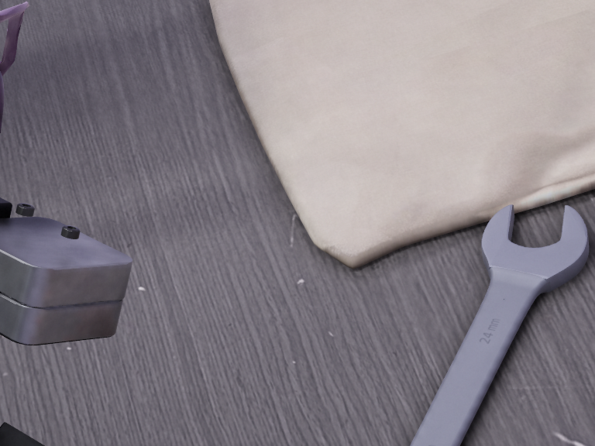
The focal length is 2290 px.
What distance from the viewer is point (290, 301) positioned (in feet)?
3.392

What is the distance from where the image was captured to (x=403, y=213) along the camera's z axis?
1.051 metres

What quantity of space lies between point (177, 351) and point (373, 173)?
12.9 centimetres

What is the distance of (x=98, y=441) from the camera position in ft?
3.242

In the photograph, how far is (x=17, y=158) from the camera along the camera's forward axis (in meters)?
1.131

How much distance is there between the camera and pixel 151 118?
3.736 ft

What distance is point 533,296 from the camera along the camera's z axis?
1.007 m

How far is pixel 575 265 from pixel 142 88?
0.261 metres

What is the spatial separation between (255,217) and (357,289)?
0.235 ft

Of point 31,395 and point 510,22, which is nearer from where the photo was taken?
point 31,395

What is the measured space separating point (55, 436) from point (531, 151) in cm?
25.8

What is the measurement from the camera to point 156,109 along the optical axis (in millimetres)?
1143

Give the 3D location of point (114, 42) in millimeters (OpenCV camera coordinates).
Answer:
(-95, -93, 1187)

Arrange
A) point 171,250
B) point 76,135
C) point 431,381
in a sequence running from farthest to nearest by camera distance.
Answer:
point 76,135
point 171,250
point 431,381

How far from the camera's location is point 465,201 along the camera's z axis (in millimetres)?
1052

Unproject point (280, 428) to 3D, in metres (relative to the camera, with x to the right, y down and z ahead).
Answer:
(-0.007, 0.088, 0.979)

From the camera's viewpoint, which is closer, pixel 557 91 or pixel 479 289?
pixel 479 289
